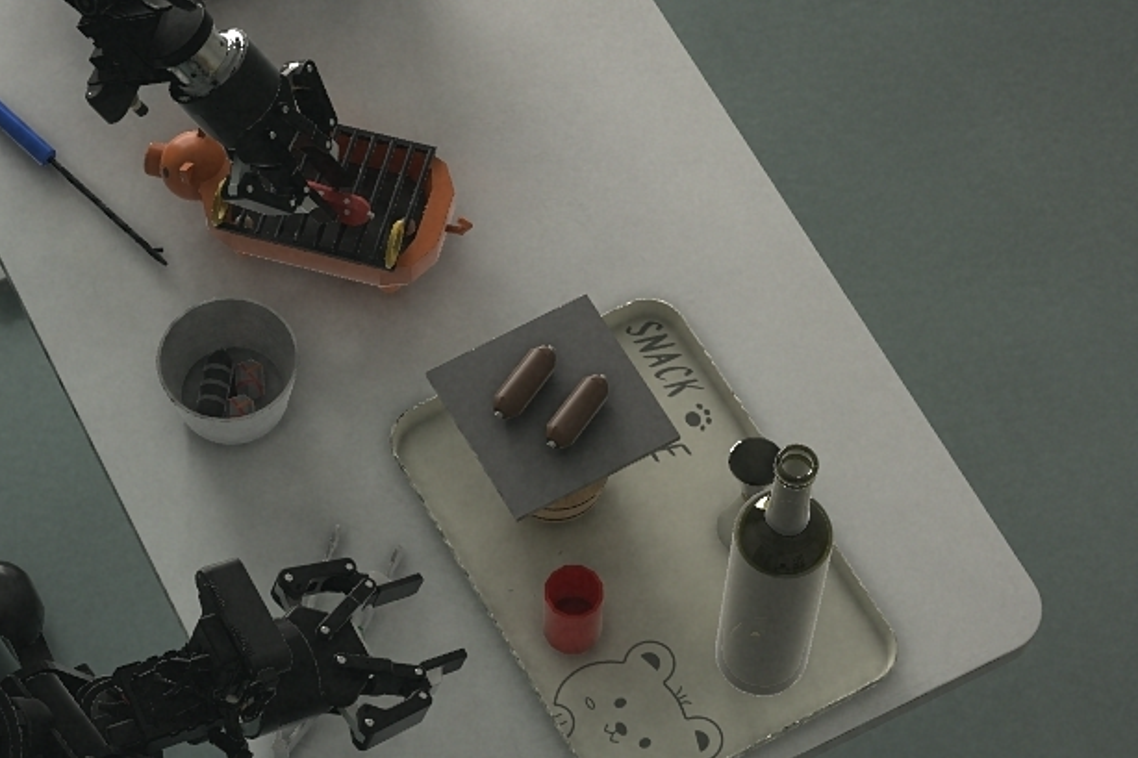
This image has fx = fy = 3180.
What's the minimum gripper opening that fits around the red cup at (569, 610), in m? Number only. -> 0.04
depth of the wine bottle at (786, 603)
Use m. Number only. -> 2.25
